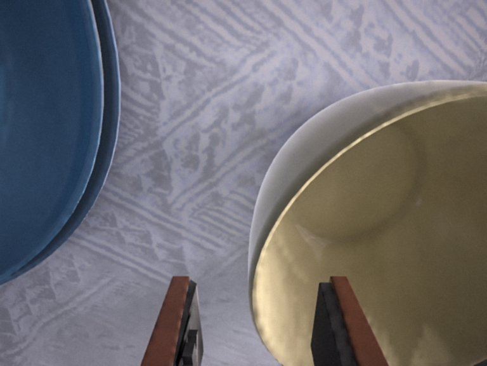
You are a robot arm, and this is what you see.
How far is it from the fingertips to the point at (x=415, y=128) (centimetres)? 10.9
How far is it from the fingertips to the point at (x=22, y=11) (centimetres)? 11.1
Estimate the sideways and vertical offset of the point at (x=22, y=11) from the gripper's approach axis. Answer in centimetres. 7.0 left / 7.3 up
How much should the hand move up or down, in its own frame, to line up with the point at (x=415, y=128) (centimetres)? 2.5 up
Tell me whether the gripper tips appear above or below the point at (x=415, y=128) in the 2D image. below
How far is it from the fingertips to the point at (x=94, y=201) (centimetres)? 7.5
